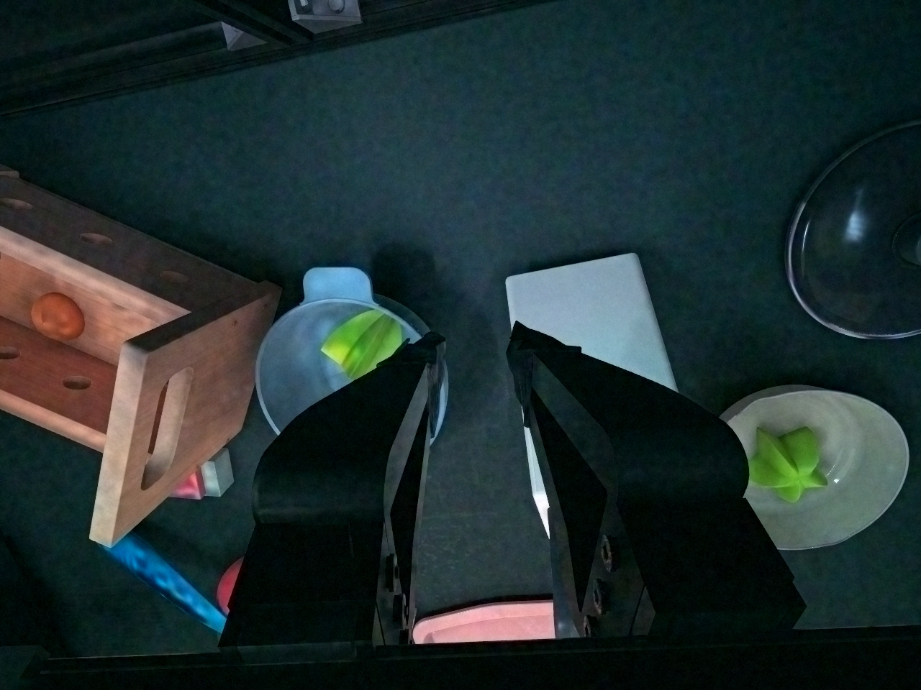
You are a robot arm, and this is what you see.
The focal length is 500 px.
fingertips to the star at (773, 463) under 0.1 m?
Answer: no
Would the gripper have to move left or right to meet the long blue toy at (138, 562)?
Answer: left
Please report the left/right offset of the brown oval toy at (51, 320) from the gripper.
Answer: left: 0.284 m
Am I to the right of the spot at pixel (686, 129), meaning I should slide left?
Answer: no
How much farther forward along the tool axis is the brown oval toy at (51, 320) than the fingertips?
Answer: 0.176 m
Quick one: lateral offset from the jaws to the spot at pixel (805, 412)?
Answer: right: 0.222 m
How far are the pincers' tips from the spot at pixel (464, 82)?
Answer: 0.204 m
Estimate the camera's range to the long blue toy at (138, 562).
Answer: 0.404 m
